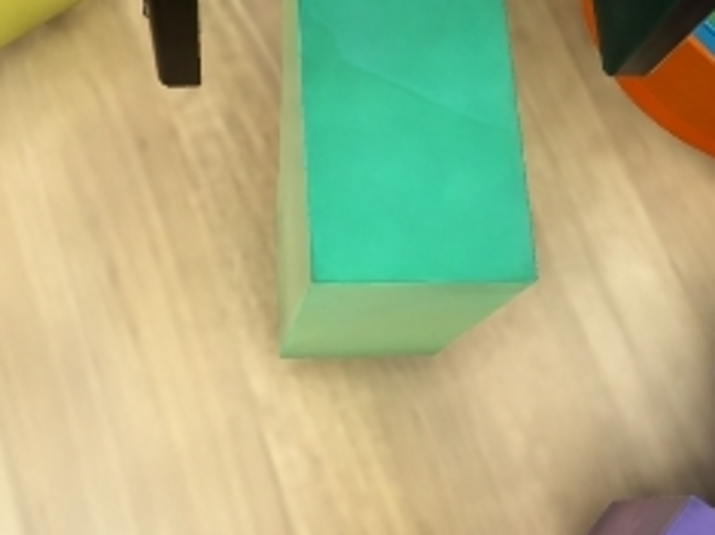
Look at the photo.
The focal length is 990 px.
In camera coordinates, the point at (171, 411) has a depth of 8.8 inches.
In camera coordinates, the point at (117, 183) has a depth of 9.3 inches.
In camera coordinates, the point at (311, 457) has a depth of 8.9 inches.
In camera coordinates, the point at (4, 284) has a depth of 8.9 inches.
